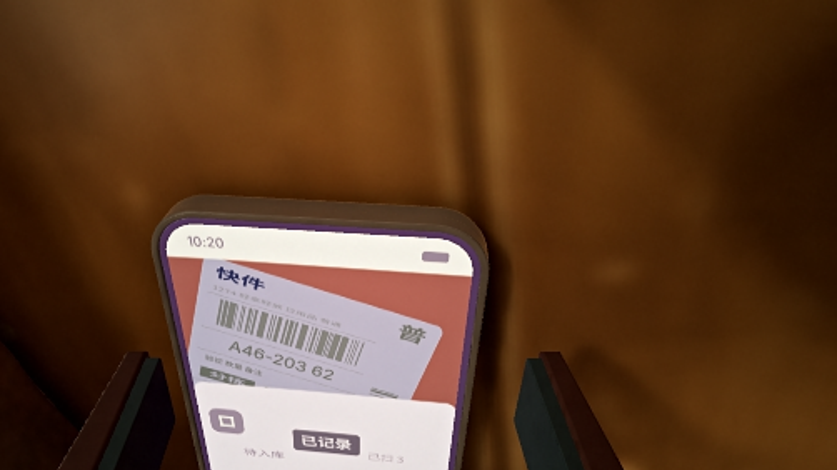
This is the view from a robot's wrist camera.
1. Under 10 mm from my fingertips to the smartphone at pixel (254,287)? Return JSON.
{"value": false}
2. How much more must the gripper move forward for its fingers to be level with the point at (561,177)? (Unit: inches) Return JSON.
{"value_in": 0.4}
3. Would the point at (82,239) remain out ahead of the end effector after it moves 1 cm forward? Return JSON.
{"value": true}
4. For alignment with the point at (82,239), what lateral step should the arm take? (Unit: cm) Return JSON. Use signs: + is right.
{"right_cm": -6.8}
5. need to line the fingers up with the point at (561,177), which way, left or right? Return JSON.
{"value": "right"}
